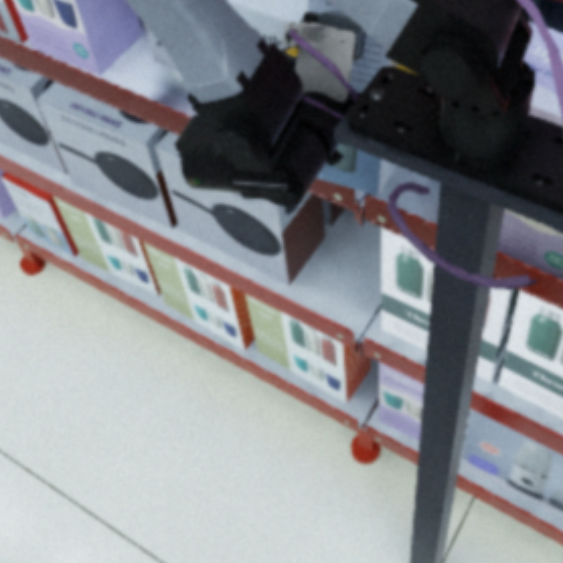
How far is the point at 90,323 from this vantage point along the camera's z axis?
191.0 centimetres

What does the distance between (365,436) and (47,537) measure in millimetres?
609

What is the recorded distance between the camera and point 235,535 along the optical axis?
5.399ft

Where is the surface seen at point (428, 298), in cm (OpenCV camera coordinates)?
(19.9, 2.0, 119.6)

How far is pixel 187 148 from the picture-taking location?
788 millimetres

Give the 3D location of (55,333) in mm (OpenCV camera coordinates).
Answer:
(-483, 105, 1904)

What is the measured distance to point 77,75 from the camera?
4.004ft

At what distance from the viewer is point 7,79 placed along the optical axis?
140.0 centimetres

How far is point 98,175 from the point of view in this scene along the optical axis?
1466 mm

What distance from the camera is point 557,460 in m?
1.337

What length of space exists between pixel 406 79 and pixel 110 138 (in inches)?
29.82

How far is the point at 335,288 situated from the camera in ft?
4.553

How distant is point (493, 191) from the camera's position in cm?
62.5

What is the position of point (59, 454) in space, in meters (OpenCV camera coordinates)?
(-0.430, 0.328, 1.757)

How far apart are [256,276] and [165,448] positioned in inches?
19.70
